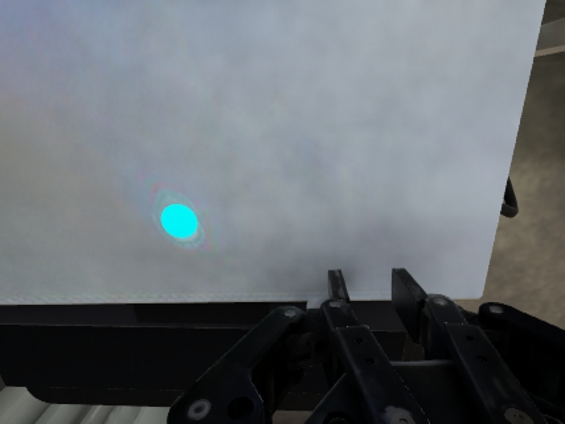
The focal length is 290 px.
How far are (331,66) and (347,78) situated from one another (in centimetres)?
1.1

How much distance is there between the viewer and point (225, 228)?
0.194 metres

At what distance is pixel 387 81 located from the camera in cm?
15.5

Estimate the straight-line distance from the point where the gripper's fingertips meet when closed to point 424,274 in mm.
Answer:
59

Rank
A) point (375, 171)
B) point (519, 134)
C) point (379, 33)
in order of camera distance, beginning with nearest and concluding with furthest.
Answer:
point (379, 33) → point (375, 171) → point (519, 134)

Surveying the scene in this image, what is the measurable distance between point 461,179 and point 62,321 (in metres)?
0.323

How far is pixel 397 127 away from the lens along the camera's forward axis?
162mm

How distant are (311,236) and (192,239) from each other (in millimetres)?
79

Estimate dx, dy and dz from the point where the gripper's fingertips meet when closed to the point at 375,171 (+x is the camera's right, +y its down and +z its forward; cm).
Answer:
(0.9, -6.6, 0.9)

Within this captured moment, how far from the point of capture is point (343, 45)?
0.151 meters

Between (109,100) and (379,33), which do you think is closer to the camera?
(379,33)

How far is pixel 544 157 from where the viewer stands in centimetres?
106.6

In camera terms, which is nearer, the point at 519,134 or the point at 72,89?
the point at 72,89

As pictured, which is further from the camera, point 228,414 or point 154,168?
point 154,168

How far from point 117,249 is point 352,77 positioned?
18.6cm

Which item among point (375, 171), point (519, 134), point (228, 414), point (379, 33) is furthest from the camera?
point (519, 134)

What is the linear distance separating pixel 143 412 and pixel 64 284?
1.157 m

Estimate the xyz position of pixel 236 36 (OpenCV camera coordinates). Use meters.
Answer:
(-0.024, -0.092, 0.155)

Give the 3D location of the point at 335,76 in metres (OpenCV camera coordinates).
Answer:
(0.029, -0.073, 0.156)

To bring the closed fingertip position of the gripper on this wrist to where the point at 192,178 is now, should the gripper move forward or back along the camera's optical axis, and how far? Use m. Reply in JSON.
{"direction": "forward", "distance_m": 0.021}

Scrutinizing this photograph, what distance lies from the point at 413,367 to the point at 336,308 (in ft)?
0.120

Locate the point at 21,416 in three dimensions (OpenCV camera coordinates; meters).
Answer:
(-0.853, 0.673, 1.034)

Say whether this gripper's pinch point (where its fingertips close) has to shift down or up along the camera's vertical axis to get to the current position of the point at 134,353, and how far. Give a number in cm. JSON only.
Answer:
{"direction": "down", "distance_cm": 9.9}

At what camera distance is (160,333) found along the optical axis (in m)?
0.293

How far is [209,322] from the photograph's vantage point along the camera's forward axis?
24.6 cm

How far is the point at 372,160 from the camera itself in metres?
0.170

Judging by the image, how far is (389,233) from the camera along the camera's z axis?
18.5 cm
